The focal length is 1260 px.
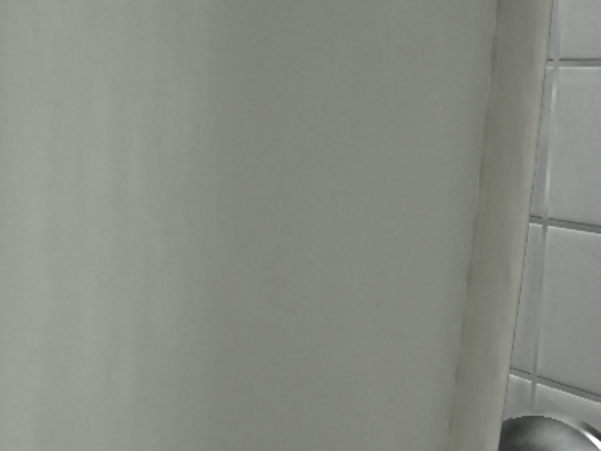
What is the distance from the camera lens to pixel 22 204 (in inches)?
8.83

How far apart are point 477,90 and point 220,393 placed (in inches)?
2.89

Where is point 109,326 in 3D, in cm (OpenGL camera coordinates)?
(-3.5, -1.9, -22.9)

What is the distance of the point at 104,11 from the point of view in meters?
0.225

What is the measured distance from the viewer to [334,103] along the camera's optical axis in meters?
0.190

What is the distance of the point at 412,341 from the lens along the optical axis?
0.575 feet

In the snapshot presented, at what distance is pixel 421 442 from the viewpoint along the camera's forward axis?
173 millimetres

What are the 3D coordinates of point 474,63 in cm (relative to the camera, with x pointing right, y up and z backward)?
(2.3, 2.1, -16.9)

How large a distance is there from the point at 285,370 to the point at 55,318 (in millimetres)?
53

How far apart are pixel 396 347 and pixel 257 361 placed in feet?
0.110

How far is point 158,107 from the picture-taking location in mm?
224

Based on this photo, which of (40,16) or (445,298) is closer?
(445,298)

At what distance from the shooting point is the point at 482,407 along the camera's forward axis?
162mm

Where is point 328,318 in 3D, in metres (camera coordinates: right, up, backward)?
(0.004, -0.014, -0.190)

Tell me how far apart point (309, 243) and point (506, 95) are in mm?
45

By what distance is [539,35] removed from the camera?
0.158m

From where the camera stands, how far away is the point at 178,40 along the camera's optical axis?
221 mm

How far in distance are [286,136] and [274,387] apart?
4.0 centimetres

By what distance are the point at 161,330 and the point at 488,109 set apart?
0.085m
